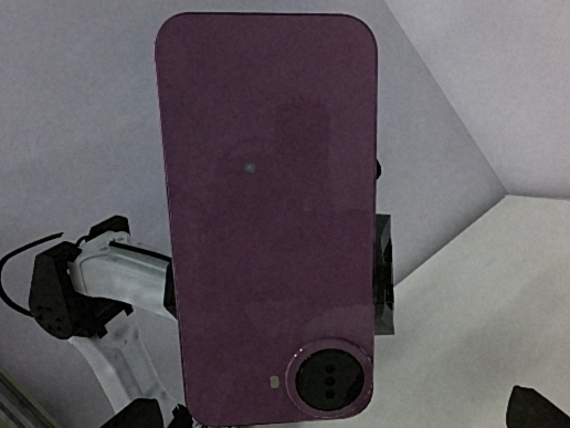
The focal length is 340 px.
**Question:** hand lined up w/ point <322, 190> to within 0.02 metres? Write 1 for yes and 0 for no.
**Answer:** 0

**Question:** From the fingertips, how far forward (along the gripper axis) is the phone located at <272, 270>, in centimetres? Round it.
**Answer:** 4 centimetres forward.

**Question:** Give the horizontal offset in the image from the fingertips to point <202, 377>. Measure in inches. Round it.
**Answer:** Roughly 2 inches to the left.

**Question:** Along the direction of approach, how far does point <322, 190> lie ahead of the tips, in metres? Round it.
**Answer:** About 0.05 metres, forward only.

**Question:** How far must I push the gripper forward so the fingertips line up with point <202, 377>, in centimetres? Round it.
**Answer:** 3 centimetres.

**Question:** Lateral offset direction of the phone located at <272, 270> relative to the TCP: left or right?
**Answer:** The phone located at <272, 270>? left.

